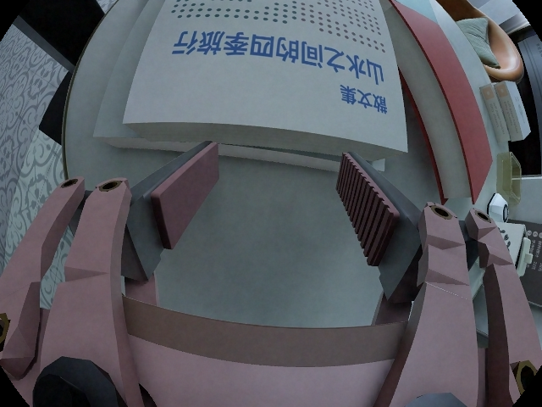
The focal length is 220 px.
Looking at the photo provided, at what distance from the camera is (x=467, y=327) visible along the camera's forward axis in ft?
0.050

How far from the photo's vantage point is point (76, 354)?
1.1 cm

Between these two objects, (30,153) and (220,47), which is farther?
(30,153)

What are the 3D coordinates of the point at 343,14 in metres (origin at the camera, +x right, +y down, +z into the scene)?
(0.052, -0.136, 0.109)

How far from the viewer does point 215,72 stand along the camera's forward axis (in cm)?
9.7

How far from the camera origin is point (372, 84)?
4.39 inches

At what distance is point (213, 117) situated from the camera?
9.8cm

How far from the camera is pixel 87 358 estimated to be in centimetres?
1.1

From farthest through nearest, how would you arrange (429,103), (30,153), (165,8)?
(30,153), (429,103), (165,8)

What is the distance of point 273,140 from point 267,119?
24 mm

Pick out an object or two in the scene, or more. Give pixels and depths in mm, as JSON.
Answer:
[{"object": "red book", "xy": [438, 119], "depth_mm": 154}, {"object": "translucent yellow container", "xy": [507, 186], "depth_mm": 225}]

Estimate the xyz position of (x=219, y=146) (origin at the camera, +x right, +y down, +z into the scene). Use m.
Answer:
(-0.036, -0.040, 0.146)

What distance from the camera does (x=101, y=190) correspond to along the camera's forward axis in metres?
0.040

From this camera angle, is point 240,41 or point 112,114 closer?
point 240,41

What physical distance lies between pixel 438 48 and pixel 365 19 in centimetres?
11.8

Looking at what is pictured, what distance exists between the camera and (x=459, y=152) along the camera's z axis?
0.481 ft

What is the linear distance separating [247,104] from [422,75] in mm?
176

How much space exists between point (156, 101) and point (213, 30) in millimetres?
55
